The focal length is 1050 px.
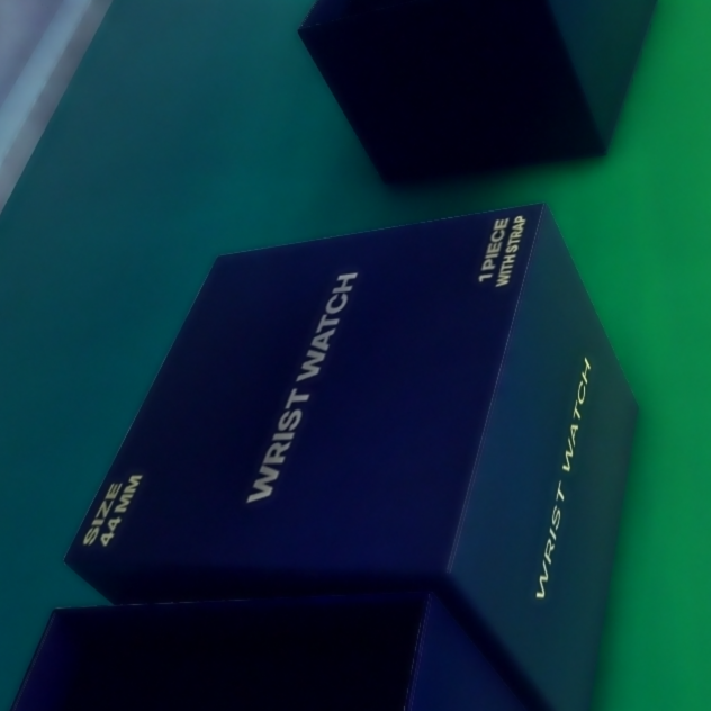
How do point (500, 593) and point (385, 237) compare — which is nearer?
point (500, 593)

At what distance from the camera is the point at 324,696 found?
18.7 centimetres

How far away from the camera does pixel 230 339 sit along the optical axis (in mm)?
248

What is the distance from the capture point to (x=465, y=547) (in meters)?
0.181

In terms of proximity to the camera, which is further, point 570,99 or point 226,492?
point 570,99

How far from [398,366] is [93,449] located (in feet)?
0.620

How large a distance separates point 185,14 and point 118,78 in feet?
0.189

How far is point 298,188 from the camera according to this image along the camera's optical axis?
425 millimetres

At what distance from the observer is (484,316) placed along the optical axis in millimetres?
213

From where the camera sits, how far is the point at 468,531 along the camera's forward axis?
0.599 ft

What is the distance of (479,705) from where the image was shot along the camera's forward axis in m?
0.187

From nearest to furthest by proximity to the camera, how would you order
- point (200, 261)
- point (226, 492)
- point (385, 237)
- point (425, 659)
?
point (425, 659) < point (226, 492) < point (385, 237) < point (200, 261)

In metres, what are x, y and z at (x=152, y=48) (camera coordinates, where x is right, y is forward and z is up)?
(-0.116, 0.601, 0.175)

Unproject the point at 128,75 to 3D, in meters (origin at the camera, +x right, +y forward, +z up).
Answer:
(-0.127, 0.590, 0.157)

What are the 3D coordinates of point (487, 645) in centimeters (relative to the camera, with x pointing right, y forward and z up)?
(2.4, 19.3, -5.3)

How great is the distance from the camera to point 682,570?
0.781 feet

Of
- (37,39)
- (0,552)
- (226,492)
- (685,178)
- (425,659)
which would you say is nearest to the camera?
(425,659)

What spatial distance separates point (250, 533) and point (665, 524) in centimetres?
10.4

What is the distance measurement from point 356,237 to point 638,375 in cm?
8.8

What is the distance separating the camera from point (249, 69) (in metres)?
0.523

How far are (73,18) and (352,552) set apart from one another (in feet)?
1.831

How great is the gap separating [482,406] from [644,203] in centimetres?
15.5

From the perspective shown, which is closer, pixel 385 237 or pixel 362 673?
pixel 362 673
